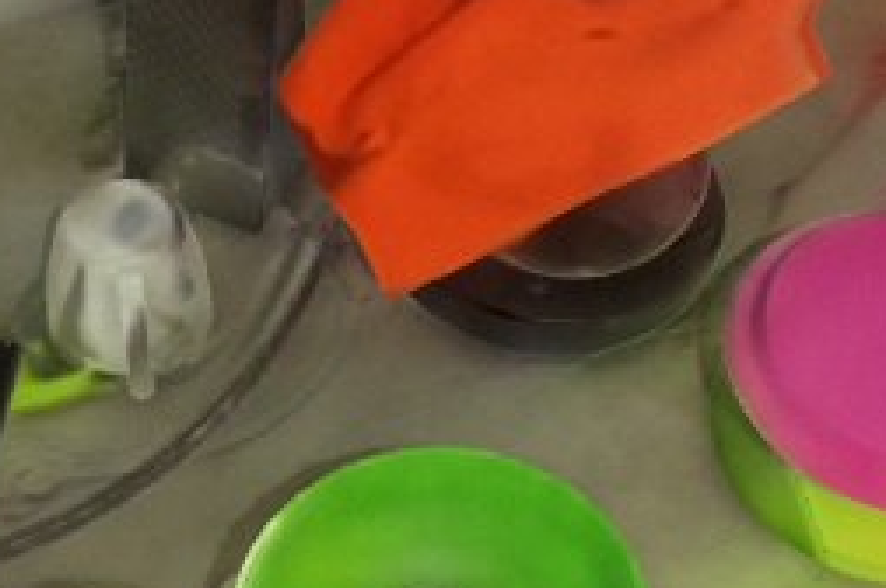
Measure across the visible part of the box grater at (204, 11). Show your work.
True size ≈ 8.1 cm
Edge pixels: (126, 15), (304, 6)
Size in pixels = √((304 - 126)² + (15 - 6)²) = 178 px
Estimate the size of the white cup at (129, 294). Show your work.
True size ≈ 9.6 cm
Edge pixels: (129, 179), (129, 391)
Size in pixels = 391 - 179 = 212 px
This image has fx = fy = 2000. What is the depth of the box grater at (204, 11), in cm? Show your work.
Distance from the camera = focal length · true size / size in pixels = 2000 · 8.1 / 178 = 91.0 cm
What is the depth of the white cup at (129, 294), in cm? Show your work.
Distance from the camera = focal length · true size / size in pixels = 2000 · 9.6 / 212 = 90.6 cm
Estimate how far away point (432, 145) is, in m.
0.849
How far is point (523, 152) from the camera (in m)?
0.856
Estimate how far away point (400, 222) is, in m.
0.857
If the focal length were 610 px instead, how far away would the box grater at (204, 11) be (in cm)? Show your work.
Distance from the camera = focal length · true size / size in pixels = 610 · 8.1 / 178 = 27.8 cm
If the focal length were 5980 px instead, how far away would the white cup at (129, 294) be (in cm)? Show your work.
Distance from the camera = focal length · true size / size in pixels = 5980 · 9.6 / 212 = 270.8 cm
